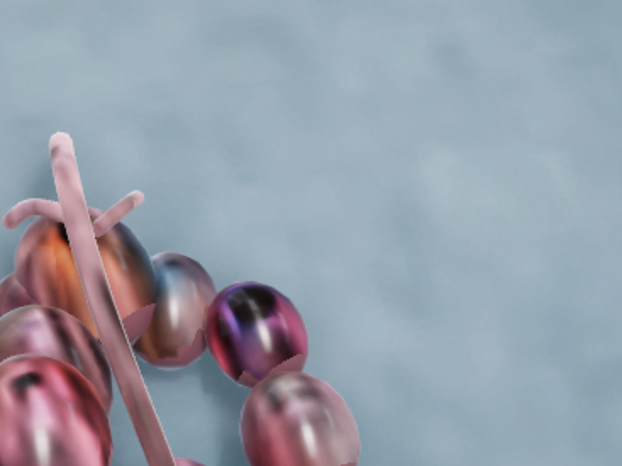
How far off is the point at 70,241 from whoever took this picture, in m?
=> ~0.323 metres
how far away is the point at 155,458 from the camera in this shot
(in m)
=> ~0.317 metres
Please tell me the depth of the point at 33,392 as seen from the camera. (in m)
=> ~0.305 metres
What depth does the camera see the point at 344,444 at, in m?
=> ~0.326 metres
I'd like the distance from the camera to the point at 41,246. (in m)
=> ~0.337 metres
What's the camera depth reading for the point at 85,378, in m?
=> ~0.313 metres
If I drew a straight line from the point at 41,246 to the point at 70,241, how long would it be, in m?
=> ~0.015 metres
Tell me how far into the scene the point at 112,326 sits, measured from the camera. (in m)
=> ~0.318 metres
